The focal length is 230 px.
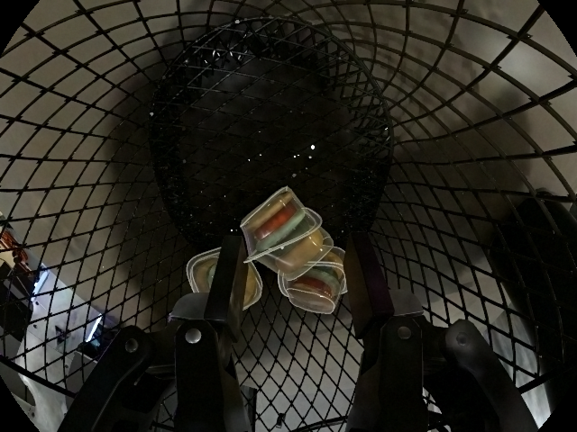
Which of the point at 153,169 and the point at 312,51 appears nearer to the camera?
the point at 312,51

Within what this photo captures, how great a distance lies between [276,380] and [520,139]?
575mm

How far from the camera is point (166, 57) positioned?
6.6 cm

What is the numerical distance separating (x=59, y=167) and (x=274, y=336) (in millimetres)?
251

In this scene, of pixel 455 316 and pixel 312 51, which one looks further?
pixel 455 316

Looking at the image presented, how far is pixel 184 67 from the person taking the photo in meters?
0.068

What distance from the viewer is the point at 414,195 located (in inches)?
4.32

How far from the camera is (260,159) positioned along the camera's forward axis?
98mm

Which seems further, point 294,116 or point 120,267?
point 120,267

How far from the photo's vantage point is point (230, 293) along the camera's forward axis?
0.212ft

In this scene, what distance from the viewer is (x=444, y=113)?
0.263 feet

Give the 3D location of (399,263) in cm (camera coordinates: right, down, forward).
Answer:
(7.9, 3.4, 14.6)

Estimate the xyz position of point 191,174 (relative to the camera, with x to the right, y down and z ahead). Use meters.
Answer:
(-0.047, -0.020, 0.101)

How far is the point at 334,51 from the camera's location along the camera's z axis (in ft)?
0.216

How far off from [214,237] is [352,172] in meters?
0.084

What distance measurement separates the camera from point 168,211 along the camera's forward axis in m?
0.111

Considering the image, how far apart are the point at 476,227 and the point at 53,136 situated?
0.946ft

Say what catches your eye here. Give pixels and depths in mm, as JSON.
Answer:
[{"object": "burger", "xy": [289, 229], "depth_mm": 83}, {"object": "black basket", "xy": [330, 38], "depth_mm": 62}]
